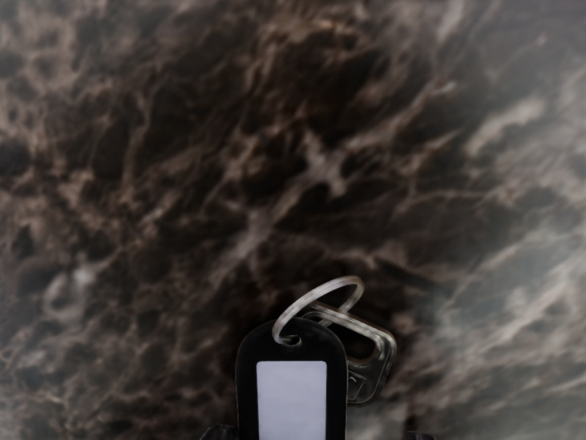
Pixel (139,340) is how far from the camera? It's roughly 91 millimetres from the lens.
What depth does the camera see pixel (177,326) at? About 90 millimetres from the camera.
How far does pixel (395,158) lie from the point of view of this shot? Pixel (395,158) sits about 80 millimetres away.
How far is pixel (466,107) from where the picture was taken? Depth: 77 millimetres.
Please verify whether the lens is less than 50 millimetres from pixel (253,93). No.
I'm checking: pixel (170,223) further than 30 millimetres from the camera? Yes.
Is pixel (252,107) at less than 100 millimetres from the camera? Yes.
